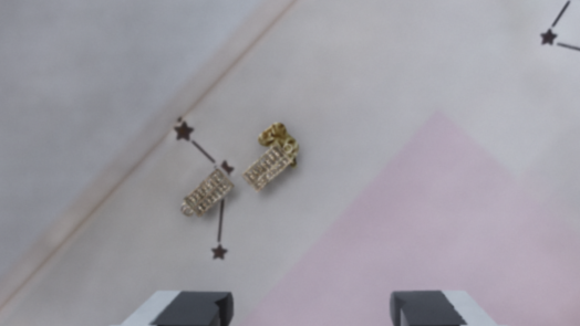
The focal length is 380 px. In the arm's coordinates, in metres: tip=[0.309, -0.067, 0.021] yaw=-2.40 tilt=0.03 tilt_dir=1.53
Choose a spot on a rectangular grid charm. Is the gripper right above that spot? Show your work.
Rectangular grid charm: pixel (200, 185)
Where the gripper would land: (317, 253)
Offset right in the picture ≈ -0.038 m
Offset up in the picture ≈ 0.022 m
Picture right, in the arm's axes = (cos(yaw), sin(yaw)) = (cos(-2.40), sin(-2.40)) = (-0.737, -0.675)
Picture up, in the arm's axes = (-sin(yaw), cos(yaw)) = (0.675, -0.737)
Move = offset right · picture right + offset up · picture up = -0.038 · (-0.737, -0.675) + 0.022 · (0.675, -0.737) = (0.043, 0.009) m
New position = tip + move = (0.309, -0.067) + (0.043, 0.009) = (0.352, -0.058) m
Length of the move = √(0.043² + 0.009²) = 0.044 m
Lined up (within 0.02 m)? 0.044 ≥ 0.02, so no
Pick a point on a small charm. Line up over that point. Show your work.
Small charm: pixel (276, 132)
Where the gripper would land: (317, 253)
Offset right in the picture ≈ -0.014 m
Offset up in the picture ≈ 0.040 m
Picture right, in the arm's axes = (cos(yaw), sin(yaw)) = (cos(-2.40), sin(-2.40)) = (-0.737, -0.675)
Picture up, in the arm's axes = (-sin(yaw), cos(yaw)) = (0.675, -0.737)
Move = offset right · picture right + offset up · picture up = -0.014 · (-0.737, -0.675) + 0.040 · (0.675, -0.737) = (0.037, -0.020) m
New position = tip + move = (0.309, -0.067) + (0.037, -0.020) = (0.346, -0.087) m
Length of the move = √(0.037² + (-0.020)²) = 0.042 m
Lined up already (within 0.02 m)? 0.042 ≥ 0.02, so no
